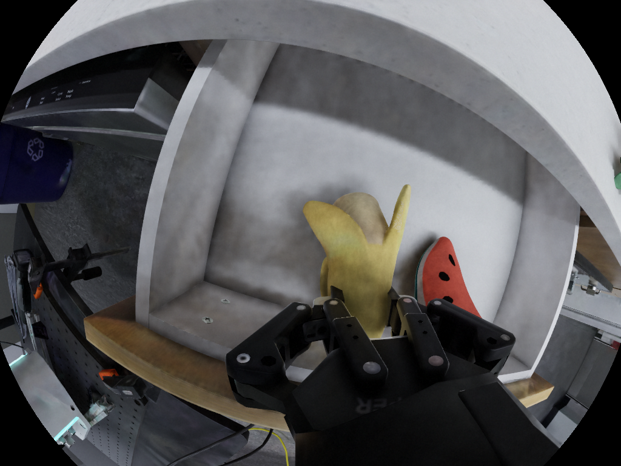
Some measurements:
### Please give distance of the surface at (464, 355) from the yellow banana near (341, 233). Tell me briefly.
I'd say 10.7 cm.

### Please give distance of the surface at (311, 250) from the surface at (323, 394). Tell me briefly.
I'd say 15.5 cm.

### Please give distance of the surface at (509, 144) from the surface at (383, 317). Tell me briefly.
I'd say 29.7 cm.

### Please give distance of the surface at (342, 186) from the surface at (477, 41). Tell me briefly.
I'd say 16.9 cm.

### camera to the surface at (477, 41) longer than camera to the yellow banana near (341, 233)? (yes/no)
no

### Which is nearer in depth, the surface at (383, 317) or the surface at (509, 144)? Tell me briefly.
Pretty sure it's the surface at (383, 317).

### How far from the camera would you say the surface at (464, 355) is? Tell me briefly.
The surface at (464, 355) sits about 9.1 cm away.

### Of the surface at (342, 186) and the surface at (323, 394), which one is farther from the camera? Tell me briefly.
Probably the surface at (342, 186).

